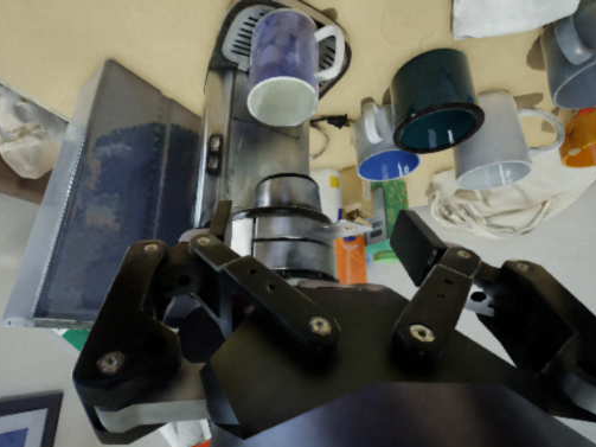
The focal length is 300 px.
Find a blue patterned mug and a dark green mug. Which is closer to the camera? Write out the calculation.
Blue patterned mug: pixel (290, 37), depth: about 30.9 cm
Dark green mug: pixel (430, 110), depth: about 36.2 cm
Comparison: 30.9 < 36.2
Answer: blue patterned mug
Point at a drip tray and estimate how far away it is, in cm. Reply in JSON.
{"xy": [229, 48], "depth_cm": 37.2}
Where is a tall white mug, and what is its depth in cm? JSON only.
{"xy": [495, 154], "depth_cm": 40.8}
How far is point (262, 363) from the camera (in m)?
0.074
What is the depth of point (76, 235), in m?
0.334
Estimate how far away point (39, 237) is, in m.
0.367
